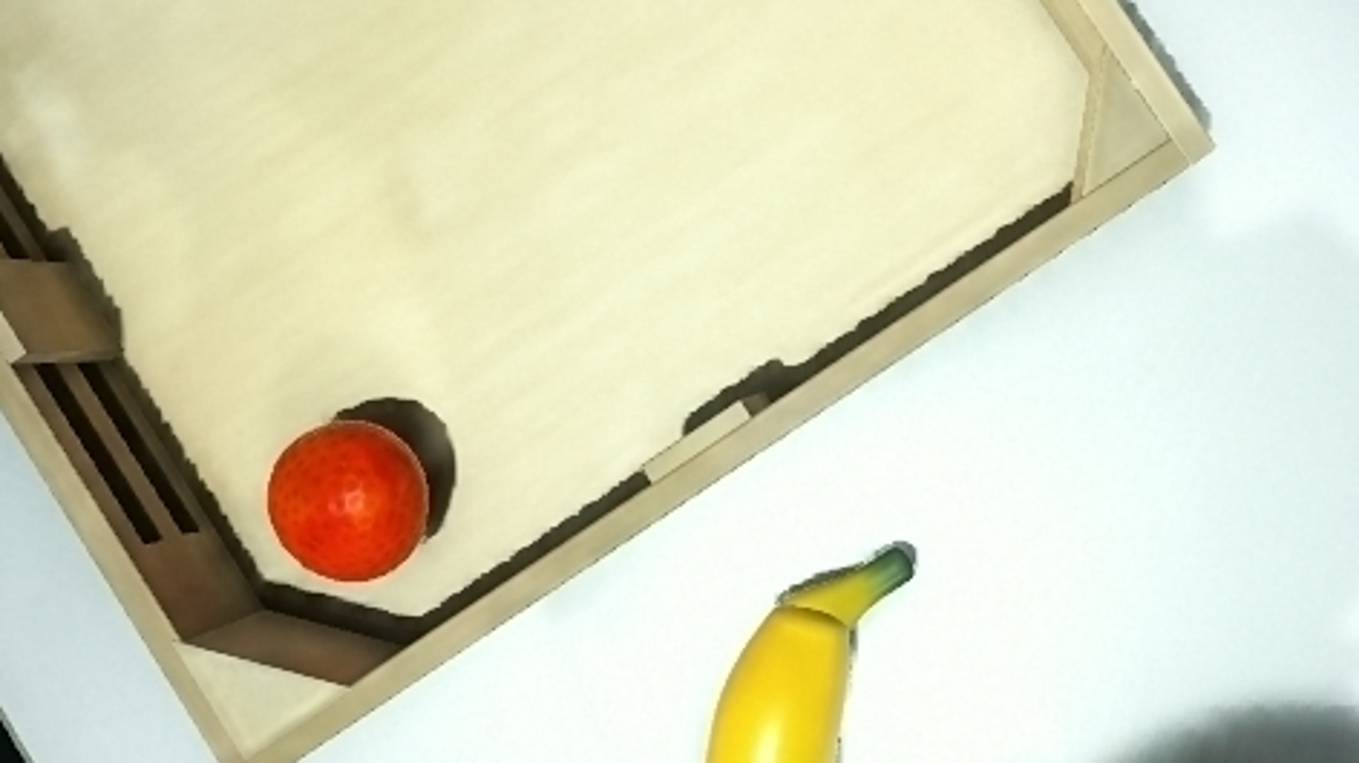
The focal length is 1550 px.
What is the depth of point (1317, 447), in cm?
44.0
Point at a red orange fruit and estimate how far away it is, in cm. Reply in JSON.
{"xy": [364, 482], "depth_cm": 40.4}
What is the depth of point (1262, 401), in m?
0.44
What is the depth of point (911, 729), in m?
0.44
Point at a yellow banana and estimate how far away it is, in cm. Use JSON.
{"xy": [784, 701], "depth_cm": 41.0}
